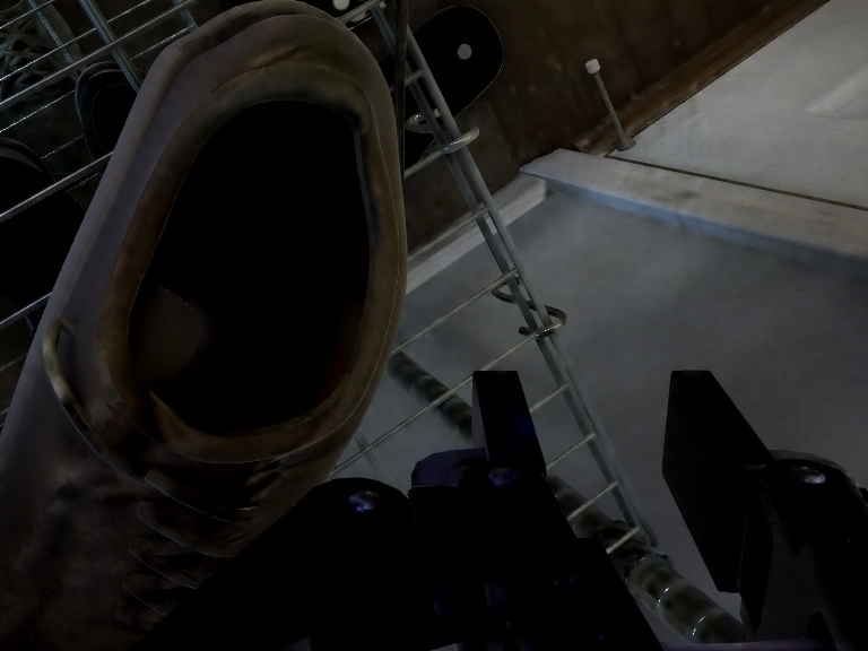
- the wire shoe rack at [659, 590] left/right from fingers: Right by 0.081 m.
- the surface at [311, 404] left/right from fingers: Left by 0.067 m.
- the surface at [661, 598] left/right from fingers: Right by 0.081 m.
- the surface at [18, 553] left/right from fingers: Left by 0.149 m.
- the surface at [18, 553] depth along approach from the jaw tips: 0.087 m.
- camera depth of the wire shoe rack at [659, 590]: 0.437 m.
